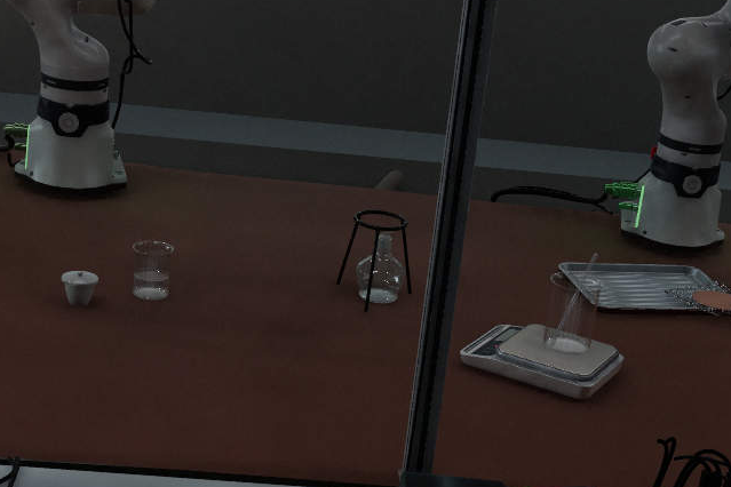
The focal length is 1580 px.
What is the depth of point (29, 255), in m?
2.393
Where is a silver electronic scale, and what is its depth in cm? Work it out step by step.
Location: (530, 367)
Endpoints: (479, 337), (611, 377)
Span in the image = √((611 - 479)² + (377 - 337)²) = 138 px
True span ≈ 20.0 cm
Distance = focal length × true span / span in the image = 1580 × 20.0 / 138 = 229.0 cm
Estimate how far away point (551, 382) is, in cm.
214.1
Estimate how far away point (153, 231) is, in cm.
256.0
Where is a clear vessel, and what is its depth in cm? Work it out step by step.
Location: (563, 308)
Endpoints: (568, 355), (578, 273)
Span in the image = √((578 - 568)² + (355 - 273)²) = 83 px
True span ≈ 11.9 cm
Distance = focal length × true span / span in the image = 1580 × 11.9 / 83 = 226.5 cm
